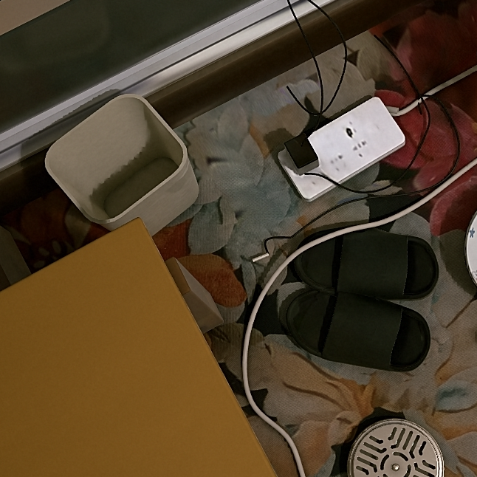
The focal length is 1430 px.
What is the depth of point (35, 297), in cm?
178.9
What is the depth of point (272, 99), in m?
2.21
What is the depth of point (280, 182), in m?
2.17
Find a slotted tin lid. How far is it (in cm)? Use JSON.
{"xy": [399, 471], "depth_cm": 202.5}
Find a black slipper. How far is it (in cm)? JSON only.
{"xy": [334, 331], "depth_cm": 206.4}
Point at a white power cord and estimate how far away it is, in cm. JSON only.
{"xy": [260, 412], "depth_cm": 208.3}
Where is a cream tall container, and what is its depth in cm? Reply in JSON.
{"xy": [130, 158], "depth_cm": 214.5}
